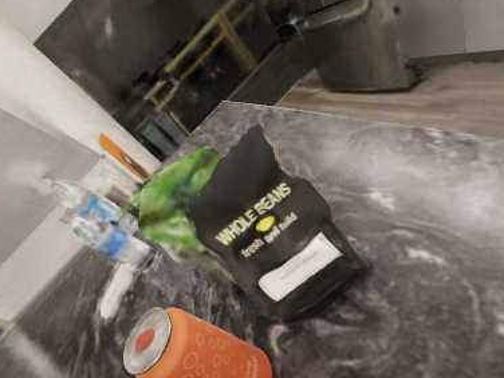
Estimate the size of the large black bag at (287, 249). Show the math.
Real size ≈ 19.9 cm
Edge pixels: (215, 167), (333, 301)
Size in the image = √((333 - 215)² + (301 - 167)²) = 179 px
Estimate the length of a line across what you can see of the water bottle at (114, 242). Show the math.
Real size ≈ 19.7 cm
Edge pixels: (70, 218), (153, 264)
Size in the image = √((153 - 70)² + (264 - 218)²) = 95 px
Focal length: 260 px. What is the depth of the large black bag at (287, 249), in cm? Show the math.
Depth = focal length · real size / size in the image = 260 · 19.9 / 179 = 28.9 cm
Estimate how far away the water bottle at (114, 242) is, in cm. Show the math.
Depth = focal length · real size / size in the image = 260 · 19.7 / 95 = 53.9 cm
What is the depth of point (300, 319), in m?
0.306
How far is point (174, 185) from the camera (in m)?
0.297
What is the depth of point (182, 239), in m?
0.341
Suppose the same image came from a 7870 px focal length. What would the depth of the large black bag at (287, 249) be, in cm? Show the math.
Depth = focal length · real size / size in the image = 7870 · 19.9 / 179 = 874.9 cm
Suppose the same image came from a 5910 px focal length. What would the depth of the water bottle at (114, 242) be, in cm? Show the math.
Depth = focal length · real size / size in the image = 5910 · 19.7 / 95 = 1225.5 cm
